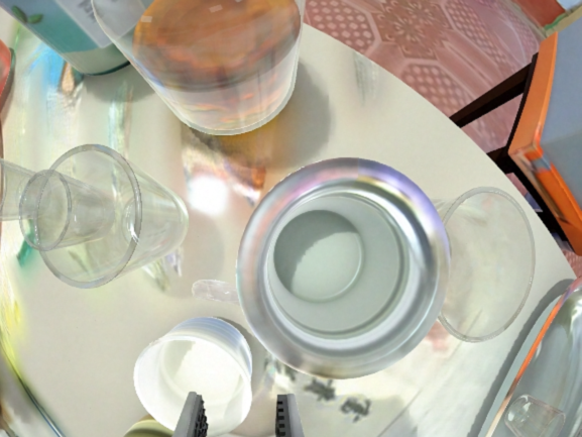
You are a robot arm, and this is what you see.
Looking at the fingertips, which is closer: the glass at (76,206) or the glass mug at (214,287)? The nearer one: the glass mug.
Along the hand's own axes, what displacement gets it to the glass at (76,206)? The TCP reaches the glass at (76,206) after a tool-frame translation of 88 mm to the left, 84 mm up and 42 mm forward.
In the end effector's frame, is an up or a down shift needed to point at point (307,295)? In the gripper's own frame, the vertical direction toward point (307,295) is up.
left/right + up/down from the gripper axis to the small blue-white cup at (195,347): Go 36 mm to the left and 16 mm down.
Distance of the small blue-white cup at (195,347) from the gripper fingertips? About 80 mm.
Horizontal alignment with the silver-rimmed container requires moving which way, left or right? right
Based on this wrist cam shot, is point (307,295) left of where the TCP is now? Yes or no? No.
